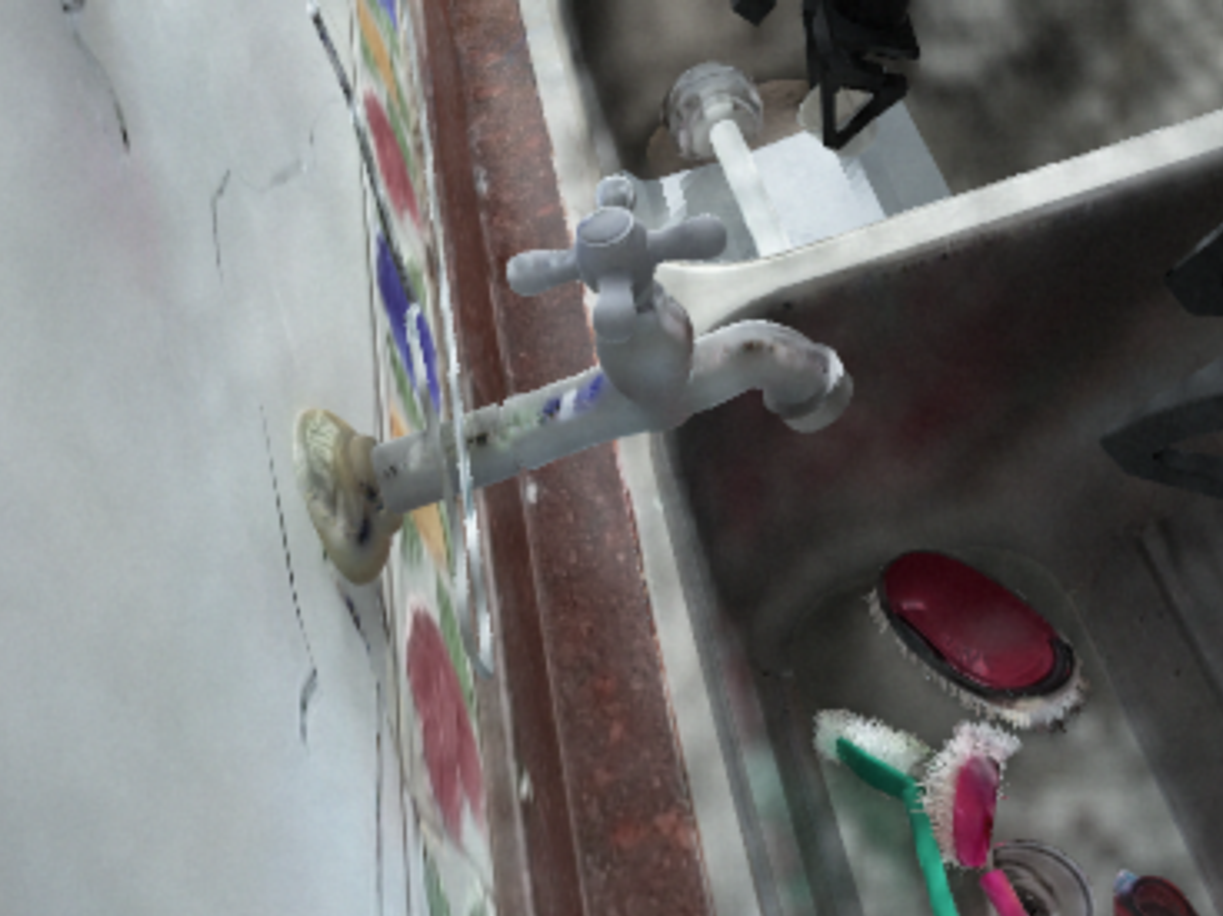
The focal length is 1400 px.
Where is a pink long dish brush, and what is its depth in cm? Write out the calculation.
Position in the image: (961, 844)
Opposite edges: (943, 859), (980, 726)
Span in pixels = sqrt((980 - 943)^2 + (859 - 726)^2) = 138 px
Actual span: about 7.4 cm
Distance = focal length * actual span / span in pixels = 1400 * 7.4 / 138 = 75.1 cm
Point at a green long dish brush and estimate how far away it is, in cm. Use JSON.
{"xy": [904, 767], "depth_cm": 77.9}
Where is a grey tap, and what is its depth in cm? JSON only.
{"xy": [621, 394], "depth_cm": 42.6}
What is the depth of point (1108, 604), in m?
0.821
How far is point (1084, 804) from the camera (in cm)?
76.8
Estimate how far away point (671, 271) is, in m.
0.785
